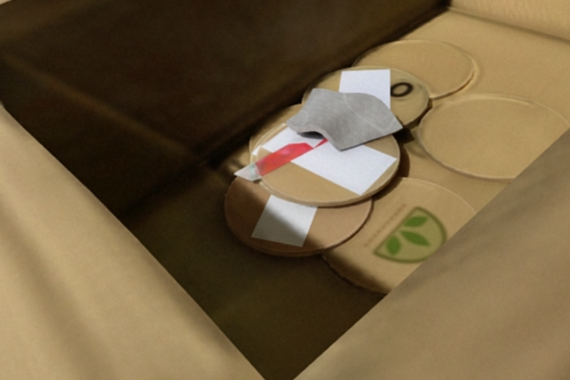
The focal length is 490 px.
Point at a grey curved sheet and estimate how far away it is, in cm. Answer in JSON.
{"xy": [376, 121], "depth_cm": 19.4}
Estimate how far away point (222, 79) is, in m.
0.201
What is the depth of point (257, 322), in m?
0.155
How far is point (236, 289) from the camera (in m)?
0.166
